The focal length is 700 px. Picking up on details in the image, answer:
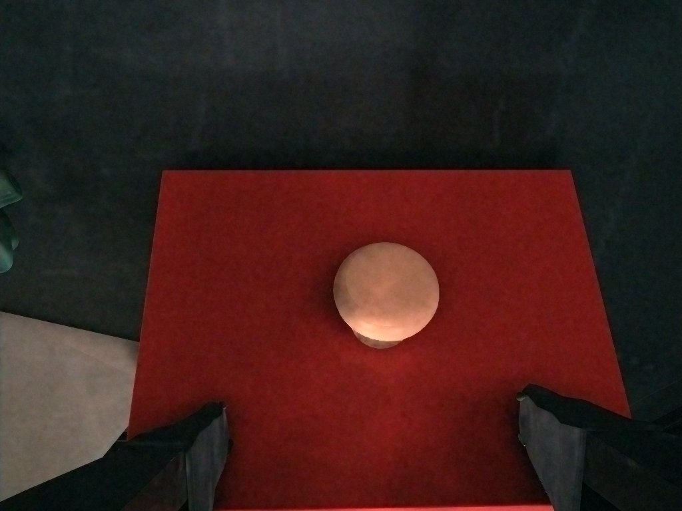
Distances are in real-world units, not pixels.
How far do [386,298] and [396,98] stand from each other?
58 millimetres

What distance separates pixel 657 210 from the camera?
0.23 metres

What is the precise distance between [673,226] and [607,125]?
67 mm

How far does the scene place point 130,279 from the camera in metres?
0.26

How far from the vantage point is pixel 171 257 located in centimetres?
17.4

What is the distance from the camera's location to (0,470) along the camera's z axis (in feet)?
0.85

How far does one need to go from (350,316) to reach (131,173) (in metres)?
0.09

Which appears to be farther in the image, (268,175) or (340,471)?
(268,175)

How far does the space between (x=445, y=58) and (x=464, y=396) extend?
79 mm

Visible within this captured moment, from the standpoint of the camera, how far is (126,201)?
8.47 inches

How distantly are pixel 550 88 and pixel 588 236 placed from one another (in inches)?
3.18

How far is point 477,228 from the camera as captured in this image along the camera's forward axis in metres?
0.18

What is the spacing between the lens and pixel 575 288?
0.17 metres

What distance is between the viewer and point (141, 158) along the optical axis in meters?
0.20

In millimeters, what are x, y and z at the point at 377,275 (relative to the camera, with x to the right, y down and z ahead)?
(8, 4, 149)

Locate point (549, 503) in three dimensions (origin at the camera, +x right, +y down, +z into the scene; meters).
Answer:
(0.043, 0.051, 0.145)

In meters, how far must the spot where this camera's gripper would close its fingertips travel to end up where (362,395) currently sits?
0.007

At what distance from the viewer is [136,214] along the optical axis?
222mm

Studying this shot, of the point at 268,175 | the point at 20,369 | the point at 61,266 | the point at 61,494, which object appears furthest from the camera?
the point at 20,369

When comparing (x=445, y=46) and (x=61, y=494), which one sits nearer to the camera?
(x=61, y=494)

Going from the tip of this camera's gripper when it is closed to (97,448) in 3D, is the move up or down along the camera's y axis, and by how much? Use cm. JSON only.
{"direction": "down", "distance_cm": 4.5}

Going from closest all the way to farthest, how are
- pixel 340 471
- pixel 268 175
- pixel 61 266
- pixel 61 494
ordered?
pixel 61 494, pixel 340 471, pixel 268 175, pixel 61 266

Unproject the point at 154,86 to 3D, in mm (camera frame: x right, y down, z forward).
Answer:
(-46, -41, 171)

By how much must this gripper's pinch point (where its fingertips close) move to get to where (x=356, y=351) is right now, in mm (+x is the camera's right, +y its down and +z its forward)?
(-3, -11, 12)

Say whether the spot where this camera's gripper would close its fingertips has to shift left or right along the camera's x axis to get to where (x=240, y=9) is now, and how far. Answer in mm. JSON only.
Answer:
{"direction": "left", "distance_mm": 28}

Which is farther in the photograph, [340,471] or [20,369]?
[20,369]

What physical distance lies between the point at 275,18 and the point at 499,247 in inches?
3.08
